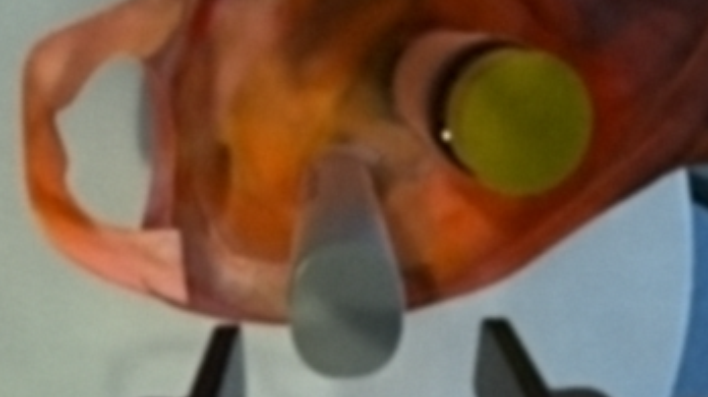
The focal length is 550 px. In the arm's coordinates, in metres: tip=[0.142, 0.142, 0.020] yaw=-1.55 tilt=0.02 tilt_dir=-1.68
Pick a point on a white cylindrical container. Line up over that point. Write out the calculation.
White cylindrical container: pixel (346, 186)
Going straight down, the gripper lands at: (357, 317)
Offset right in the image ≈ -0.002 m
Offset up in the image ≈ 0.022 m
Image right, in the arm's axes = (cos(yaw), sin(yaw)) = (cos(-1.55), sin(-1.55)) = (0.021, -1.000)
Image up, in the arm's axes = (-sin(yaw), cos(yaw)) = (1.000, 0.021)
Move = offset right * image right + offset up * image up = -0.002 * (0.021, -1.000) + 0.022 * (1.000, 0.021) = (0.022, 0.002) m
Goal = tip + move = (0.142, 0.142) + (0.022, 0.002) = (0.164, 0.144) m
Distance to move = sqrt(0.022^2 + 0.002^2) = 0.022 m
Lined up already (within 0.02 m)? 0.022 >= 0.02, so no
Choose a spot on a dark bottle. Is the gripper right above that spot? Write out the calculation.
Dark bottle: pixel (438, 70)
Going straight down, the gripper lands at: (357, 317)
Offset right in the image ≈ 0.026 m
Offset up in the image ≈ 0.062 m
Image right, in the arm's axes = (cos(yaw), sin(yaw)) = (cos(-1.55), sin(-1.55)) = (0.021, -1.000)
Image up, in the arm's axes = (-sin(yaw), cos(yaw)) = (1.000, 0.021)
Move = offset right * image right + offset up * image up = 0.026 * (0.021, -1.000) + 0.062 * (1.000, 0.021) = (0.063, -0.025) m
Goal = tip + move = (0.142, 0.142) + (0.063, -0.025) = (0.205, 0.117) m
Distance to move = sqrt(0.063^2 + (-0.025)^2) = 0.068 m
Lined up (within 0.02 m)? 0.068 >= 0.02, so no
